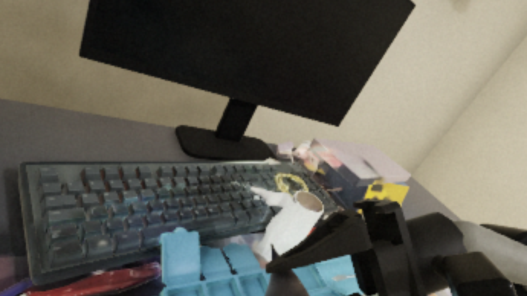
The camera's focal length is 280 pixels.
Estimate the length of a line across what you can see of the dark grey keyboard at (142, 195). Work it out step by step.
Actual size ≈ 33.3 cm
Endpoints: (23, 225), (268, 164)
Size in the image = √((268 − 23)² + (225 − 164)²) = 252 px
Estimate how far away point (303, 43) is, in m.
0.539
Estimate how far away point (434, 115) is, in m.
1.731
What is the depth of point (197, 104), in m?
0.898
